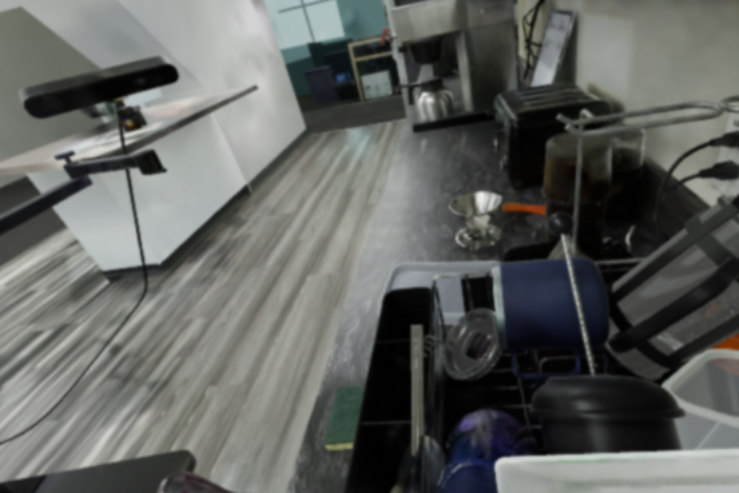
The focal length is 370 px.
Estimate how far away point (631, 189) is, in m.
0.718
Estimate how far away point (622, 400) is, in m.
0.237
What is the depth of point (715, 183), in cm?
54.6
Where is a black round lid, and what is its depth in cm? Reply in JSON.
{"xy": [575, 410], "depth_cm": 24.5}
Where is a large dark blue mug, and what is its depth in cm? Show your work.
Pixel: (524, 285)
Edges: (531, 260), (546, 379)
Size in the image = sqrt((546 - 531)^2 + (379 - 260)^2) = 120 px
Actual size: about 11.9 cm
Distance from the camera = focal length * actual size / size in the image = 370 * 11.9 / 120 = 36.7 cm
